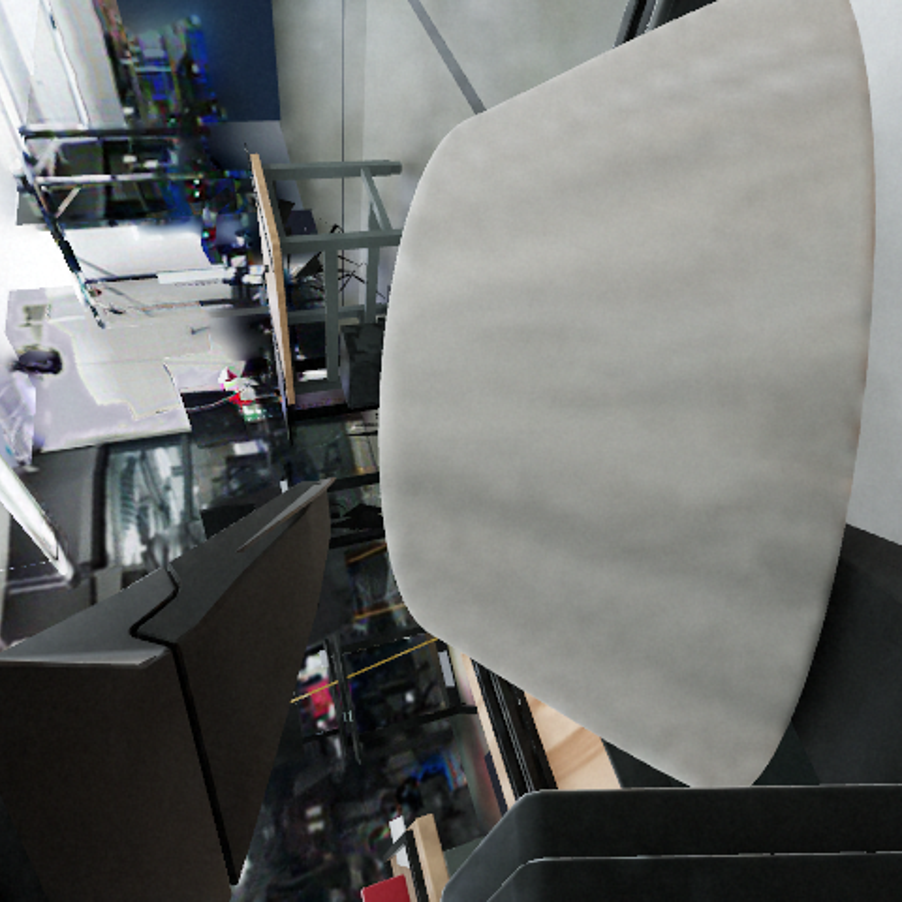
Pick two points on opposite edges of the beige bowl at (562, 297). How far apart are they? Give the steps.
Real size ≈ 11.7 cm
Edge pixels: (596, 734), (650, 30)
Size in the image = √((650 − 596)² + (734 − 30)²) = 706 px
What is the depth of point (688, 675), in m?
0.09
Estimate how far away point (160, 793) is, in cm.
5.8
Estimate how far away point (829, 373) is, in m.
0.07
